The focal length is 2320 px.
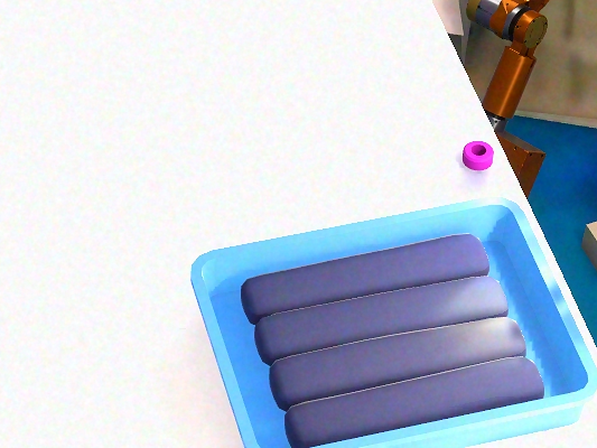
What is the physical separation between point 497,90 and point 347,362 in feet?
2.645

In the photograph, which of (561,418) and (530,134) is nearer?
(561,418)

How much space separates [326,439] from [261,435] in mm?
73

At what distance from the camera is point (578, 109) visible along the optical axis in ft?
10.259

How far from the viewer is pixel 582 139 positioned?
310.9 cm

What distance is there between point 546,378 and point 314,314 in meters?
0.227

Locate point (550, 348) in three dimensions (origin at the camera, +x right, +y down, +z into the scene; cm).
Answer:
(24.1, 11.9, 221.6)

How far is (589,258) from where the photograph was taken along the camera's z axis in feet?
9.703

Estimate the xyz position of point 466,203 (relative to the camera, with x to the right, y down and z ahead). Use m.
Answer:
(0.165, -0.020, 2.282)

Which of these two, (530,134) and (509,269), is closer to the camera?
(509,269)

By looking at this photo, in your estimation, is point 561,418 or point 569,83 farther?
point 569,83

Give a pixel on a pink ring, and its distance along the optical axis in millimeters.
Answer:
(476, 160), 2372 millimeters

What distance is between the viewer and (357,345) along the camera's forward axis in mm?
2170

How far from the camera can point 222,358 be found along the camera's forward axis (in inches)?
84.35

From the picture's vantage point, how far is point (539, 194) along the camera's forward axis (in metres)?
3.039

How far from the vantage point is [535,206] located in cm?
302.3

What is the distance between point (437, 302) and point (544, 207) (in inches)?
33.22

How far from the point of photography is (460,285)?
2222mm
